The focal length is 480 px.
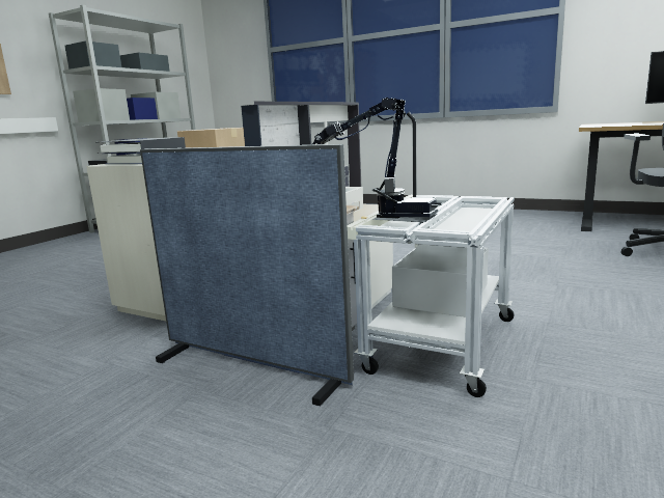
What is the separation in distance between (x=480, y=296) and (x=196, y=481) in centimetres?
93.5

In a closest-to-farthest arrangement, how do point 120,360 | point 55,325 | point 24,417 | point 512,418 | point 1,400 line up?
point 512,418
point 24,417
point 1,400
point 120,360
point 55,325

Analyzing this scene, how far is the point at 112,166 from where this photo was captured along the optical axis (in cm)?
211.2

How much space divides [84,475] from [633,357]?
1.789m

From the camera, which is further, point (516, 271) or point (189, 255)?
point (516, 271)

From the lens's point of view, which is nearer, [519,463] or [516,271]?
[519,463]

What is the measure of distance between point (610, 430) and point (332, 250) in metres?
0.930

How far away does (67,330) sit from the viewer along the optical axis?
2.194 m

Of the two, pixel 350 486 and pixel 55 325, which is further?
pixel 55 325

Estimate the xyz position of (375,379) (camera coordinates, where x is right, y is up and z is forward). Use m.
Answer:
(0.148, -0.448, 1.650)

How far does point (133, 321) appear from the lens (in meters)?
2.261

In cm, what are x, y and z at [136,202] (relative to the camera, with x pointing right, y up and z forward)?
(-85.6, 20.2, 209.9)

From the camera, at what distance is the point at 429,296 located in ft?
5.521

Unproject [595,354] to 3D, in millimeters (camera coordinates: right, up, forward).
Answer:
(953, -382, 1738)

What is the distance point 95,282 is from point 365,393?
201.8cm

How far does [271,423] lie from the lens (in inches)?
56.53

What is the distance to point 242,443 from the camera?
135.4 cm

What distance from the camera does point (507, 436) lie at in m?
1.326

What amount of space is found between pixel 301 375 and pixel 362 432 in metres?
0.389

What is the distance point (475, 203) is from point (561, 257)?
1.216 metres

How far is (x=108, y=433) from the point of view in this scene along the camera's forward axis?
143.2 centimetres

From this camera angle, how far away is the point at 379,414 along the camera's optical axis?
4.768 ft

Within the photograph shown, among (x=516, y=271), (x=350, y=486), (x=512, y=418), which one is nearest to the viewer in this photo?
(x=350, y=486)
